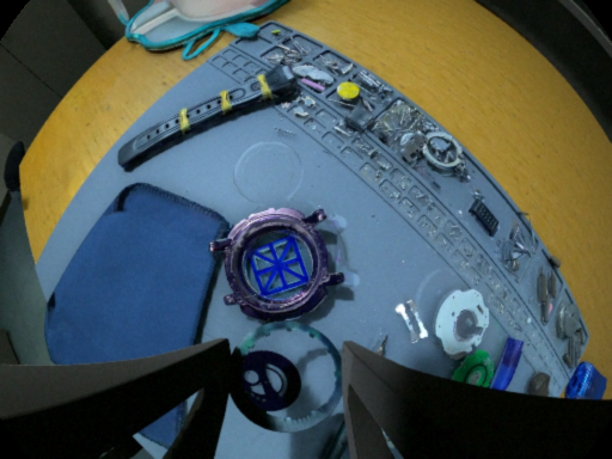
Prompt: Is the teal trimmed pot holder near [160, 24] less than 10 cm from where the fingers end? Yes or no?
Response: no

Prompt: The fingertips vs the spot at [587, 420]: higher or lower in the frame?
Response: higher

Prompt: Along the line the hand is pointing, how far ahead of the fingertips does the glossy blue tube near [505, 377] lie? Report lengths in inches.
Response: approximately 0.8 in

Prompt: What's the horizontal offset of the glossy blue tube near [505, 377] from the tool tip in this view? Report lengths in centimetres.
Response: 12.9 cm right

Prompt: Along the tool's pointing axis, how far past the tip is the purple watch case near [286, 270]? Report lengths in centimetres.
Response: approximately 5.3 cm

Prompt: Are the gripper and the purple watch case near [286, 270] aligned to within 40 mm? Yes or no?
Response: yes

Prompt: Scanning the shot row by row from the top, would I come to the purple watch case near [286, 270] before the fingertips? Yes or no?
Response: yes

